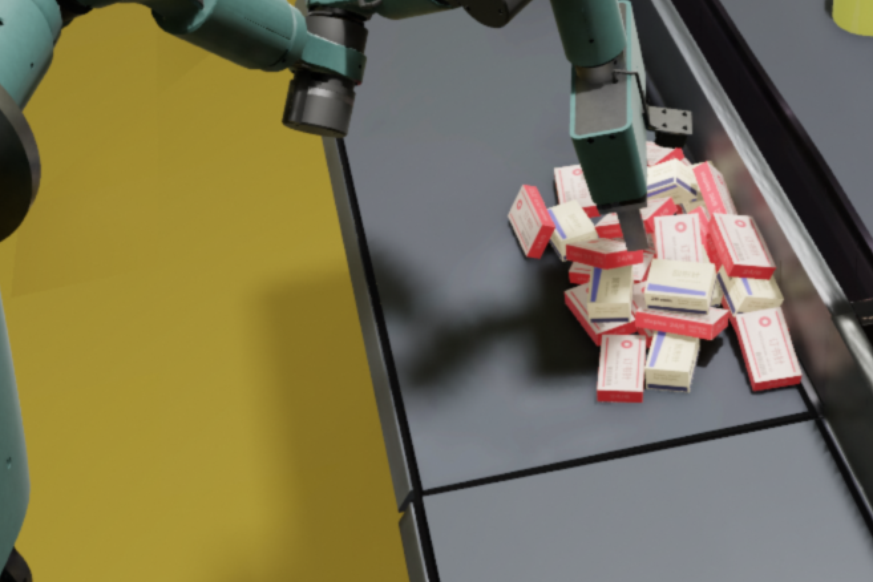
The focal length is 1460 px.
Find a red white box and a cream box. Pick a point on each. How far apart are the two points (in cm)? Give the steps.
Red white box: pixel (690, 320), depth ≈ 124.2 cm
Cream box: pixel (679, 277), depth ≈ 124.9 cm
Offset across the image ≈ 3.9 cm
Depth offset = 124.9 − 124.2 = 0.7 cm
Total distance = √(offset across the image² + depth offset²) = √(3.9² + 0.7²) = 4.0 cm
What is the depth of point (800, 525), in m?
1.126
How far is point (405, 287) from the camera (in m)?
1.427
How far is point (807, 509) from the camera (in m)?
1.135
